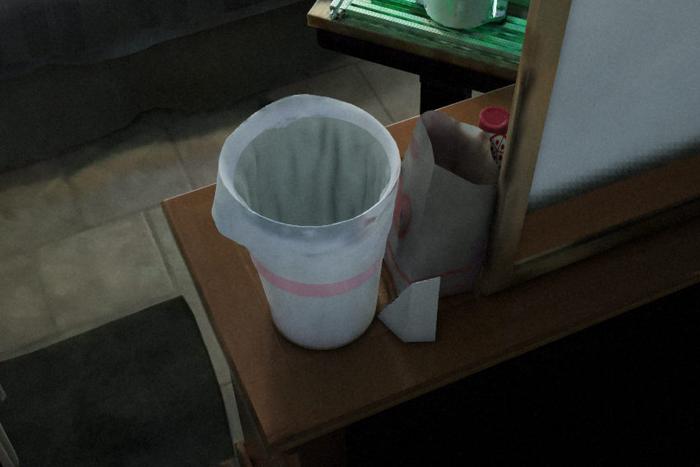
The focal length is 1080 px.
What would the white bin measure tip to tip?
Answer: roughly 0.37 m
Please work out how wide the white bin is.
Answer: roughly 0.23 m
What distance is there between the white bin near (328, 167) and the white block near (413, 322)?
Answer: roughly 0.26 m
